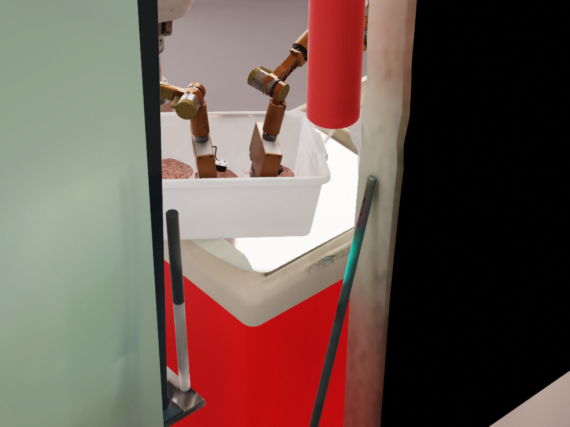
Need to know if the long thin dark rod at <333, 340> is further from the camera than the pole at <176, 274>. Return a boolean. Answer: true
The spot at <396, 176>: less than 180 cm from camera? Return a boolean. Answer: false
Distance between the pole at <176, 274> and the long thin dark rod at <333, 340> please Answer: Close to 71 cm.
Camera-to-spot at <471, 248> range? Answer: Depth: 356 cm.
